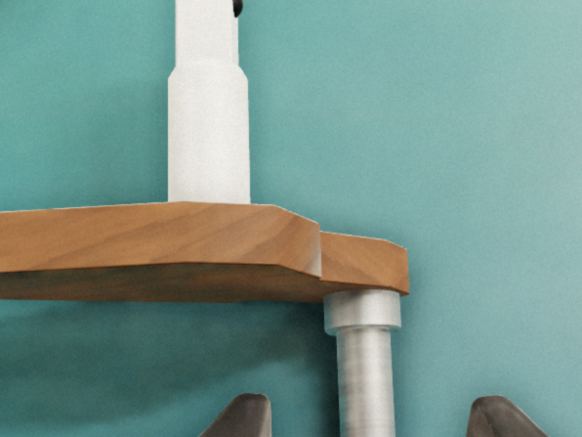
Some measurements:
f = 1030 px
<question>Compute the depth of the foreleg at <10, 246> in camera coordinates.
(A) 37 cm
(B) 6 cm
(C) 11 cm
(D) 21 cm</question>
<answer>(C)</answer>
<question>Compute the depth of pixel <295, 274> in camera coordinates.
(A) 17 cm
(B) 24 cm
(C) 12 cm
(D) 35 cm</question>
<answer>(C)</answer>
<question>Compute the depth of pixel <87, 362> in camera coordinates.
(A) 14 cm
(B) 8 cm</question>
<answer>(A)</answer>
